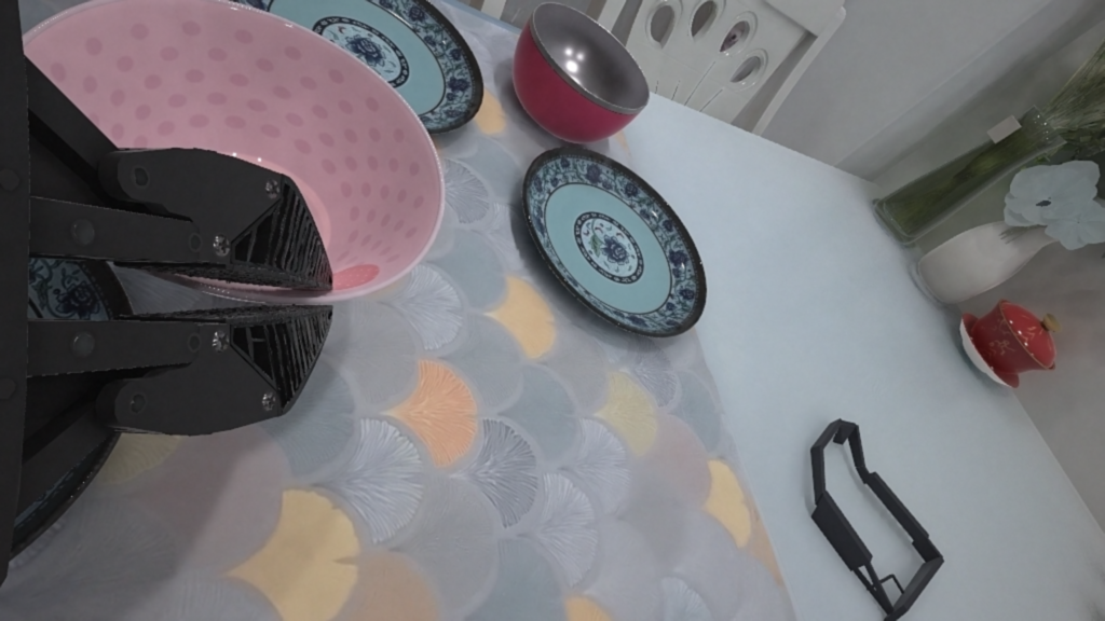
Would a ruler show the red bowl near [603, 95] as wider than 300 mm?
Nope

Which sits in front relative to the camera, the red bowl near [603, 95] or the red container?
The red bowl

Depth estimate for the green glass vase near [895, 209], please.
About 879 mm

